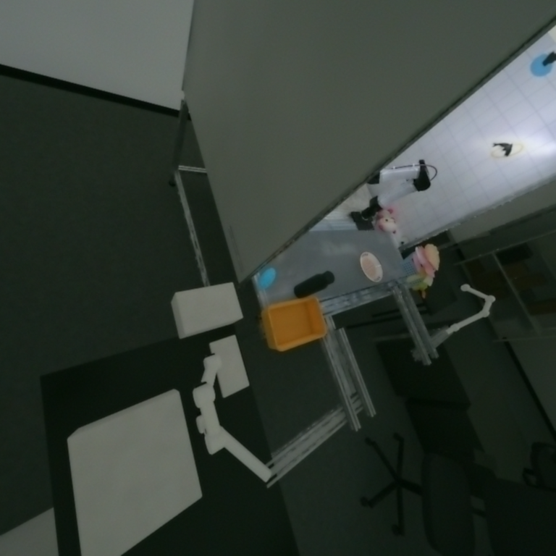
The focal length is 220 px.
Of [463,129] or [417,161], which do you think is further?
[417,161]

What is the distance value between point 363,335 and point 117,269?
6.942ft

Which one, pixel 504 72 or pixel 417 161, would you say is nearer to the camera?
pixel 504 72

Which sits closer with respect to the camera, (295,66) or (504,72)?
(295,66)

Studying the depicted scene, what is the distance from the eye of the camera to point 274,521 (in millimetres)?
637

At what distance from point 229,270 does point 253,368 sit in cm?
73.5

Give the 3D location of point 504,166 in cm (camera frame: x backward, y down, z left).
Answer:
(-111.0, -56.5, -114.3)

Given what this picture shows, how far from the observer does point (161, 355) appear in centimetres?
63.4

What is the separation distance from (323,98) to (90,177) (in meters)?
1.648

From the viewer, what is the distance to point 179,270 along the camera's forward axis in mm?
1504

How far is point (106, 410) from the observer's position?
53.9 cm

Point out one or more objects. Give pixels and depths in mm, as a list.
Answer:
- plate [372, 272]: 1283 mm
- plush toy [386, 224]: 1456 mm
- orange tub [285, 334]: 865 mm
- dark flask [324, 279]: 800 mm

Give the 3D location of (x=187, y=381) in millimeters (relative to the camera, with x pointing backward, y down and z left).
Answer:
(-644, 305, 267)

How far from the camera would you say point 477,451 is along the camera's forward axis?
1.353 m

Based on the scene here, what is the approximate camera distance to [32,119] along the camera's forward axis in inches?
53.70

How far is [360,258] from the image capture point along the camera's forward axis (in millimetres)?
1250

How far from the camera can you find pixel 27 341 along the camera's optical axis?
3.418ft

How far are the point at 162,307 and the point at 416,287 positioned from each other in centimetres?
159.7
